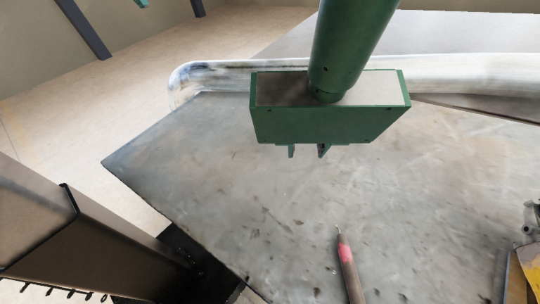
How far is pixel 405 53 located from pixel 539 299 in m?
0.75

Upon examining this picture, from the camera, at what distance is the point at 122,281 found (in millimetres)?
541

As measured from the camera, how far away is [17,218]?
32.7 centimetres

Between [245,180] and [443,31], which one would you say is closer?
[245,180]

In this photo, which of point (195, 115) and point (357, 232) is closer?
point (357, 232)

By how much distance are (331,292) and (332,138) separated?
224mm

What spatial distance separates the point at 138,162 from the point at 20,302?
1603mm

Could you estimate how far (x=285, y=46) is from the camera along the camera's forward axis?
2.959ft

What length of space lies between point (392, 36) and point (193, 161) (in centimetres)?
94.6

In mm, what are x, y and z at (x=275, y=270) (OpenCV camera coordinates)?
(8, 188, 313)

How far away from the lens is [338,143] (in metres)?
0.27

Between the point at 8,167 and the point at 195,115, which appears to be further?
the point at 195,115

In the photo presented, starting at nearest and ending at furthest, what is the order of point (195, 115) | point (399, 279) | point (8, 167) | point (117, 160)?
point (399, 279) → point (8, 167) → point (117, 160) → point (195, 115)

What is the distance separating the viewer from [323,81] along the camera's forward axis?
0.15 meters

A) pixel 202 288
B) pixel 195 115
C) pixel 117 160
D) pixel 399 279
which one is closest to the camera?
pixel 399 279

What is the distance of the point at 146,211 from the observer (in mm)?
1493

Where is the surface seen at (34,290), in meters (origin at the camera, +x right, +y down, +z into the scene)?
(-1.461, 0.860, 1.219)

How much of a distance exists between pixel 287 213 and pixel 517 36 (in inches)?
42.33

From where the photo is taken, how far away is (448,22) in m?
0.86

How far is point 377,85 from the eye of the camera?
0.19 metres

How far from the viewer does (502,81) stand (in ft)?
1.52

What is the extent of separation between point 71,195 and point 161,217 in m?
1.14

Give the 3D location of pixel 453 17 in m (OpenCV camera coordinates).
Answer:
(0.832, -0.606, 0.891)
